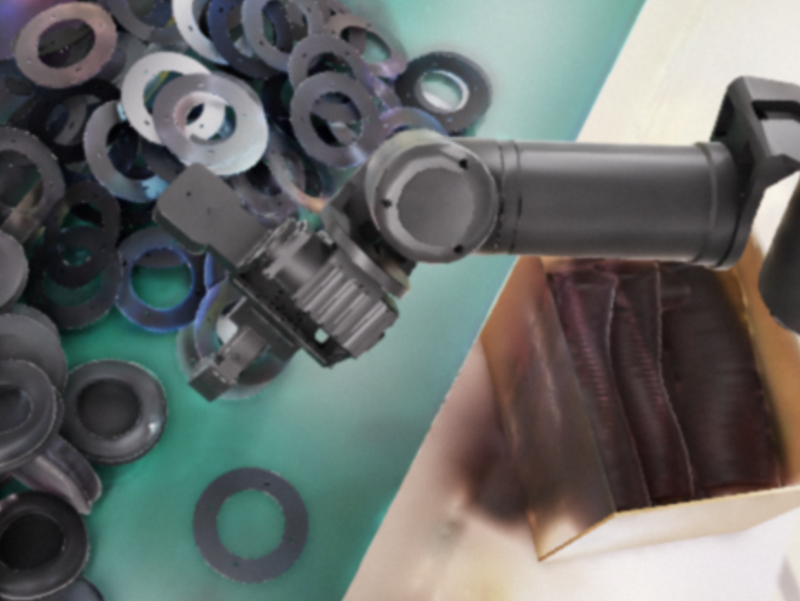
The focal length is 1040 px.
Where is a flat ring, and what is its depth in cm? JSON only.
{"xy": [38, 73], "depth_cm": 95.1}
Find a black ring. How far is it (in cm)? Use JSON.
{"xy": [35, 553], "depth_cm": 82.2}
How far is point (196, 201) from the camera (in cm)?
72.7
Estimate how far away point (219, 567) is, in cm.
84.9
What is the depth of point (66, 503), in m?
0.842
